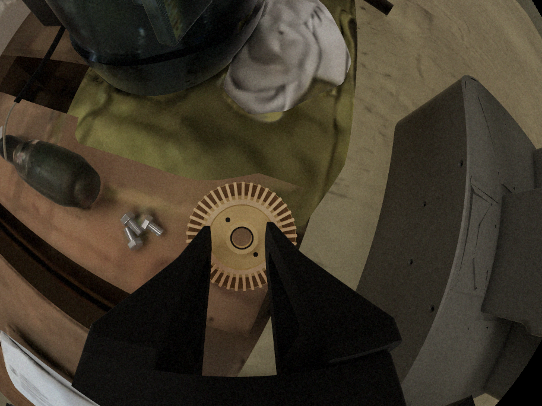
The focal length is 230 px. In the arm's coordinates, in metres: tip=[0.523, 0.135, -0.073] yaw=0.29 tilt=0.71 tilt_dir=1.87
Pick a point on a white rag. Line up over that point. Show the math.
White rag: pixel (287, 42)
Spot straight below the gripper: (238, 231)
Error right in the picture ~ 0.027 m
Error up in the picture ~ 0.102 m
Picture right, in the arm's axes = (cos(yaw), sin(yaw)) = (cos(0.29), sin(0.29)) = (0.958, 0.286)
Picture up, in the arm's axes = (-sin(yaw), cos(yaw)) = (-0.286, 0.958)
Move = error right * picture right + error up * picture up = 0.027 * (0.958, 0.286) + 0.102 * (-0.286, 0.958) = (-0.003, 0.105) m
New position = tip + move = (0.523, 0.135) + (-0.003, 0.105) = (0.520, 0.240) m
Length of the move = sqrt((-0.003)**2 + 0.105**2) = 0.105 m
Lined up already (within 0.02 m)? 0.105 >= 0.02, so no
